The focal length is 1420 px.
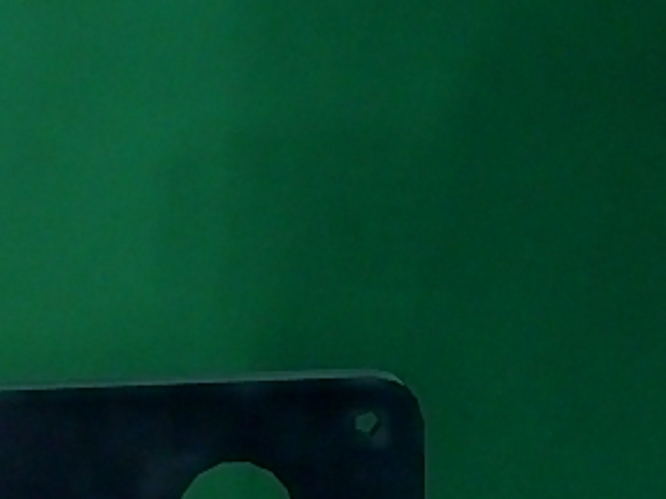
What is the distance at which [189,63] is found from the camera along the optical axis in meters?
0.144

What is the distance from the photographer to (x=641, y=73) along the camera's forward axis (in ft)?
0.498

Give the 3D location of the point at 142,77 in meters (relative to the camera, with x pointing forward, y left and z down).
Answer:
(0.143, 0.019, -0.017)

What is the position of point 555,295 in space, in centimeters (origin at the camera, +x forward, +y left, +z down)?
(15.3, -2.3, 0.5)

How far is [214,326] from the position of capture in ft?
0.485

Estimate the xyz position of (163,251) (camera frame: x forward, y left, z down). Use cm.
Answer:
(14.6, 1.8, 0.0)

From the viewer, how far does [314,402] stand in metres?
0.103

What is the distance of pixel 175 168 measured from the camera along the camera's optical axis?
145 mm

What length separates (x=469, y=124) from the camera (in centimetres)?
15.0

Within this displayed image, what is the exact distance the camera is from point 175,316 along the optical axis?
0.147 meters

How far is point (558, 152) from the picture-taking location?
0.151 m

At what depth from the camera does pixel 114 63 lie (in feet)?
0.468
